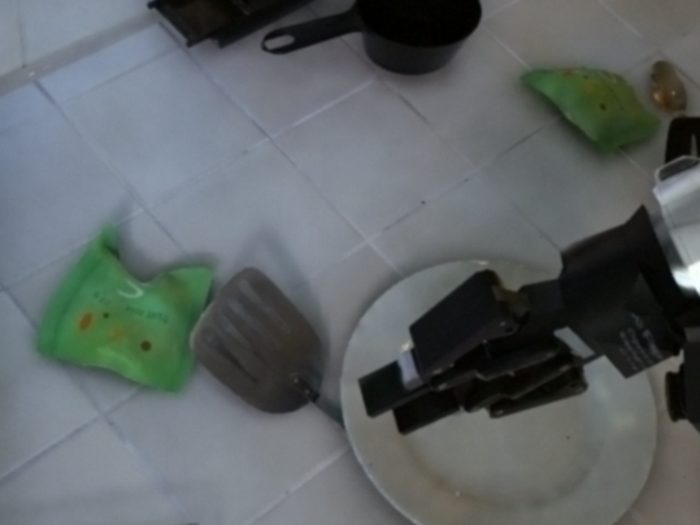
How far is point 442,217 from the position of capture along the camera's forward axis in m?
0.873

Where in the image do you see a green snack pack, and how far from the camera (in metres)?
[99, 302], 0.762 metres

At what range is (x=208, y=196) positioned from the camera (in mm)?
853

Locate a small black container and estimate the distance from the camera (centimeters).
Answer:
(409, 42), 96.2 centimeters

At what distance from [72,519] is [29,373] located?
0.330ft

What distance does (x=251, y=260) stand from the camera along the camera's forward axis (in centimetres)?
82.9

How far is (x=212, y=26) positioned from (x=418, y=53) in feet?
0.520

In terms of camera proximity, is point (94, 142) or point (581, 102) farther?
point (581, 102)

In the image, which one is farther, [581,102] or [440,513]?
[581,102]

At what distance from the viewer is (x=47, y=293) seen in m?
0.793

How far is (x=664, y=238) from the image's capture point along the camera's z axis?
574mm

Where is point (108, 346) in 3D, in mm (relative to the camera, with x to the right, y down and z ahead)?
(-150, 52, 753)

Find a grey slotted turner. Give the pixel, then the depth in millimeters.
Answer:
(298, 361), 776 millimeters

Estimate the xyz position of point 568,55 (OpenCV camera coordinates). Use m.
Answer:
(0.183, -0.174, 0.984)

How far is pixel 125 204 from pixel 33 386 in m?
0.150

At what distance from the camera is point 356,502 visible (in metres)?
0.745

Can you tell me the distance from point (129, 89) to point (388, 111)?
198 millimetres

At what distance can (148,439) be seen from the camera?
0.748 m

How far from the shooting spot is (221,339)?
76.3 cm
